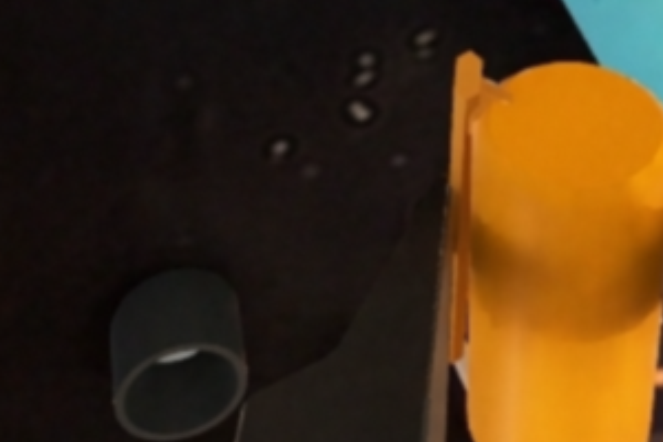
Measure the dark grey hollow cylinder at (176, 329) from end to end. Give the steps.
True size ≈ 3.1 cm
Opposite edges: (173, 270), (183, 437)
Apparent size = √((183 - 173)² + (437 - 270)²) = 167 px
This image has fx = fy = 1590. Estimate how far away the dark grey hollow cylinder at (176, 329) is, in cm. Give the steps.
Distance = focal length × true size / apparent size = 1590 × 3.1 / 167 = 29.5 cm
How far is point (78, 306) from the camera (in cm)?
28.6
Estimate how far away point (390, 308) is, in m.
0.115
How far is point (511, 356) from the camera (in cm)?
13.7
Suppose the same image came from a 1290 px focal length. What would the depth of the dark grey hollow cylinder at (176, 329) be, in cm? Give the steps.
Distance = focal length × true size / apparent size = 1290 × 3.1 / 167 = 23.9 cm
